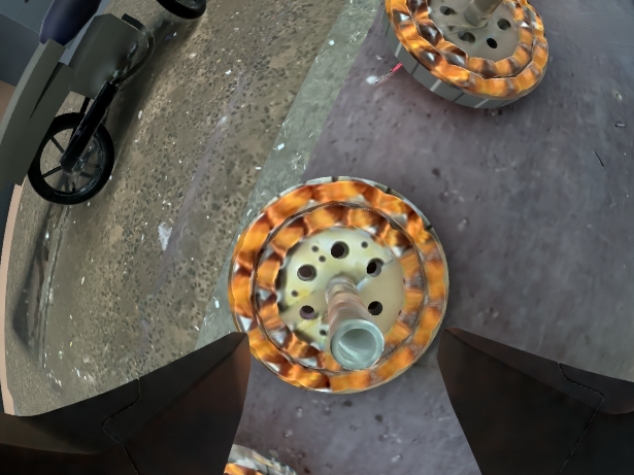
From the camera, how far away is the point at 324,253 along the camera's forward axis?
0.163 m

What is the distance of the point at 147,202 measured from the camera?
1.484m

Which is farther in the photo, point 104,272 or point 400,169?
point 104,272

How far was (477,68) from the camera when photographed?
148mm

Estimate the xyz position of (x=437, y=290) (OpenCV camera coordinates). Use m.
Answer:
(0.066, 0.029, 0.158)

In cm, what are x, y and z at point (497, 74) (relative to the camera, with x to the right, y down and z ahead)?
(11.3, -10.1, 14.9)

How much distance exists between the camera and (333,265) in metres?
0.163

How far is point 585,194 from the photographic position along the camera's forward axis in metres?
0.152

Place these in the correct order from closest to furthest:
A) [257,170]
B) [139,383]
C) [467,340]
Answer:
[139,383] → [467,340] → [257,170]

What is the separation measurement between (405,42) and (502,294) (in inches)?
6.56

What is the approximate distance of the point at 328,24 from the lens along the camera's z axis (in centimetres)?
126.6

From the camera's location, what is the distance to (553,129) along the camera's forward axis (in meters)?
0.162

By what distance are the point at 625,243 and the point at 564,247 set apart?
58 millimetres

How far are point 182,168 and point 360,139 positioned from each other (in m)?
1.439

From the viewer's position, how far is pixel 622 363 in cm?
12.9

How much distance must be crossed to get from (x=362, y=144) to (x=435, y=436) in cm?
21.0

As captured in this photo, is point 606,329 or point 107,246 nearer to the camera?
point 606,329
